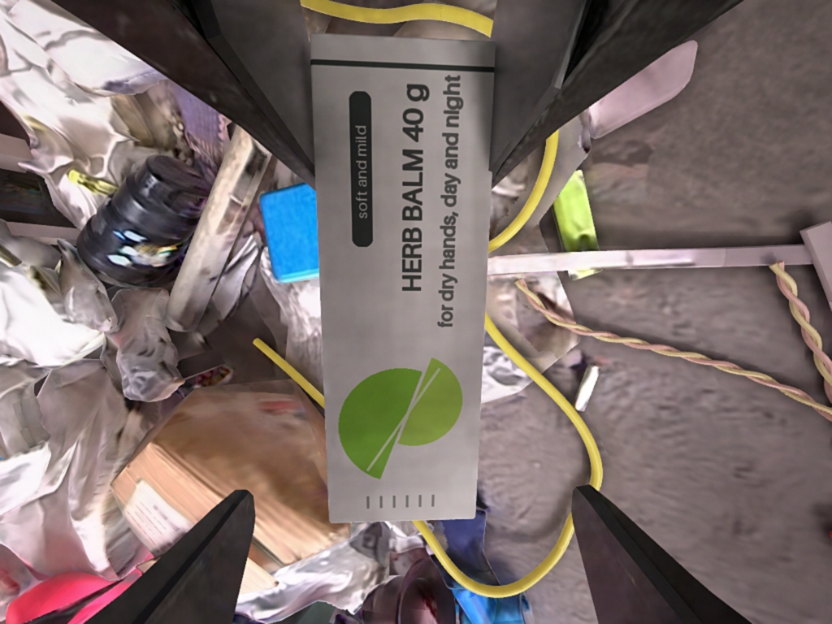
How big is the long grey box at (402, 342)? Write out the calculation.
Real span ≈ 13.3 cm
Opposite edges: (402, 36), (402, 520)
Apparent span = 520 - 36 = 484 px
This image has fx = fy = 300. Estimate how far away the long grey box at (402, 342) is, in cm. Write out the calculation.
Distance from the camera = focal length × real span / apparent span = 300 × 13.3 / 484 = 8.2 cm
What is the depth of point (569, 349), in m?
0.223
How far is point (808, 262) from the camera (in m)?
0.179
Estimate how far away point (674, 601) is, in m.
0.052
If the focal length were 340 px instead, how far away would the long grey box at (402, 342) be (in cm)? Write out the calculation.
Distance from the camera = focal length × real span / apparent span = 340 × 13.3 / 484 = 9.3 cm
